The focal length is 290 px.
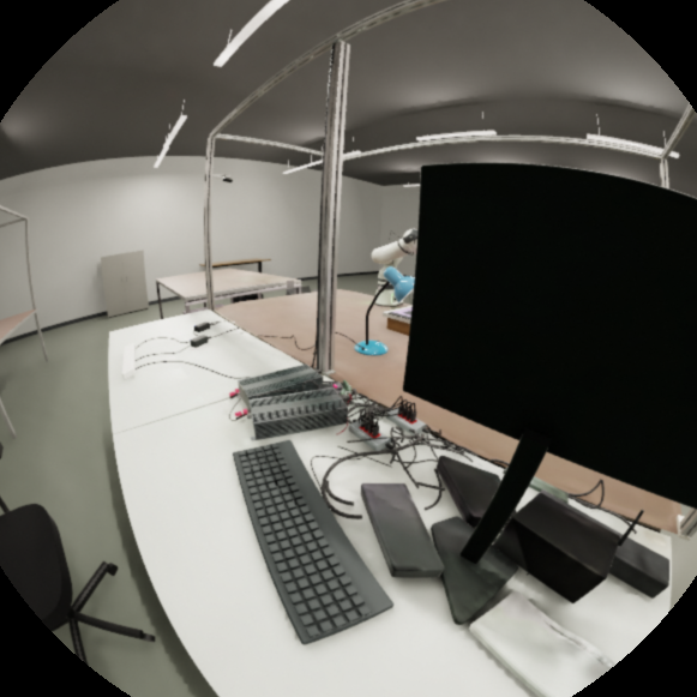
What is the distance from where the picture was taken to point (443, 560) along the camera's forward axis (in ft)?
1.140

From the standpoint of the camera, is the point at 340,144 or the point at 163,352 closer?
the point at 340,144

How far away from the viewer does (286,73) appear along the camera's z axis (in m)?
0.760

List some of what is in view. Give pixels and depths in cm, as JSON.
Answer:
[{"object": "screen", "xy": [616, 313], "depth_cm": 18.6}, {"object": "black power brick", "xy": [402, 562], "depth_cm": 33.8}, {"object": "white bag", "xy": [497, 632], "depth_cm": 20.8}, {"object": "keyboard", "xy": [305, 569], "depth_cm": 33.1}, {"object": "black box", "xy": [575, 546], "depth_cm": 25.5}]

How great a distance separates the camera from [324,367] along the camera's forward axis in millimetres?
964

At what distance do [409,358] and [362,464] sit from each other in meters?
0.315

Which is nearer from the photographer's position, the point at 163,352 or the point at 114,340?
the point at 163,352

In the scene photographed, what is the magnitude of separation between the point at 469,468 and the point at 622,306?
17.36 inches

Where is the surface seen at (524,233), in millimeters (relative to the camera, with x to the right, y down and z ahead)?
(179, -116, 236)

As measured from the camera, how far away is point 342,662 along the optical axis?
0.672 ft

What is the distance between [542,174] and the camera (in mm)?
201

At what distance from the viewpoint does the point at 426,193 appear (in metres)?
0.301

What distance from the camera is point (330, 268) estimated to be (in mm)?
848

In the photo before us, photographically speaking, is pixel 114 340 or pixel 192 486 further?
pixel 114 340

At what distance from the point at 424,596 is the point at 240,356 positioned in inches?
39.81

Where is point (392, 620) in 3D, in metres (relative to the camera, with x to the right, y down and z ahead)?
(0.060, 0.378, 0.266)

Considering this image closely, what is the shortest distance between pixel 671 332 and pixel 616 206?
0.130 metres

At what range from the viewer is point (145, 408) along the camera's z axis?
700 millimetres
